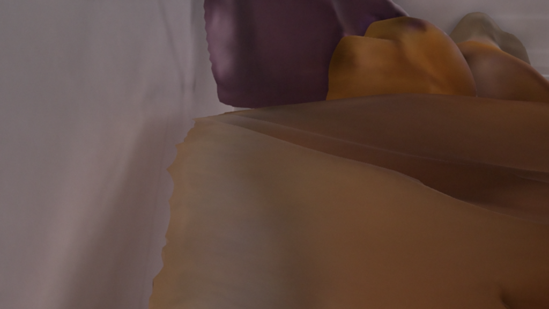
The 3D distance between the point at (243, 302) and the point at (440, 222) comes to 1.9 inches.
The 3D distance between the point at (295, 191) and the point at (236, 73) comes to 5.1 inches.
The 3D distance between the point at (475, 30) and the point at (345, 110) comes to 5.1 inches.
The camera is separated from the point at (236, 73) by 11.1 inches.
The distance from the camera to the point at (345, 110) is 9.8 inches.
